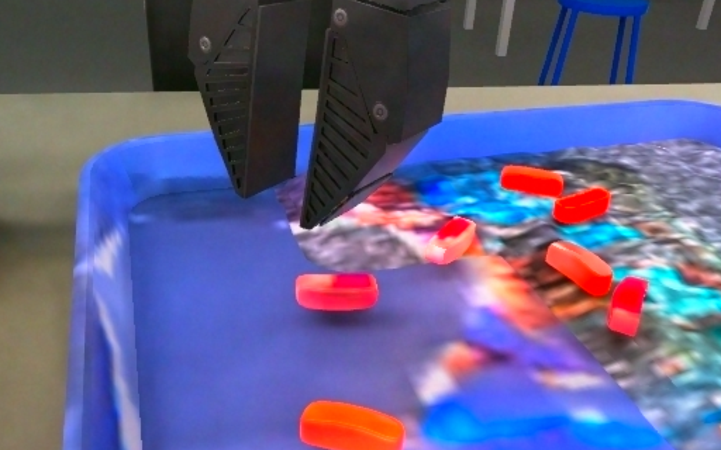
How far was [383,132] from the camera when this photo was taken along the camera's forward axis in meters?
0.196

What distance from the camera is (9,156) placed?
41.1cm

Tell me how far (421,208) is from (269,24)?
0.172 meters

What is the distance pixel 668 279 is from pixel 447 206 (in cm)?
11.3

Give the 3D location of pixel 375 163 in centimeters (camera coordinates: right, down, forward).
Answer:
(0.4, -1.8, 20.0)

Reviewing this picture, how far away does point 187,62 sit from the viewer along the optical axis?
21.85 inches

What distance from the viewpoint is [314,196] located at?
0.217 metres

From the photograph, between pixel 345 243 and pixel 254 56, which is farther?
pixel 345 243

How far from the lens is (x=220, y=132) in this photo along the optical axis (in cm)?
23.2

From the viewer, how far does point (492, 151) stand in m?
0.426

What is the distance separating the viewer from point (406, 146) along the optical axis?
0.693ft

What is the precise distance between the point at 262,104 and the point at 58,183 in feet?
0.696

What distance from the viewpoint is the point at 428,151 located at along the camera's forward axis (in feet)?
1.359

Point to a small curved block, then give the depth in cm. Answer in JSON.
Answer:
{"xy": [327, 294], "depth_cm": 27.6}

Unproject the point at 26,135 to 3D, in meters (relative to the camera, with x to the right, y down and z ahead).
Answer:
(-0.212, -0.057, 0.438)

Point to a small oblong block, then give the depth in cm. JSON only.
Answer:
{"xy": [445, 238], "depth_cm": 31.4}

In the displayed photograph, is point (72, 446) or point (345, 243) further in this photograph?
point (345, 243)

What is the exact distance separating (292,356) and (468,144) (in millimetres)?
205

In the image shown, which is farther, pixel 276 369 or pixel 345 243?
pixel 345 243
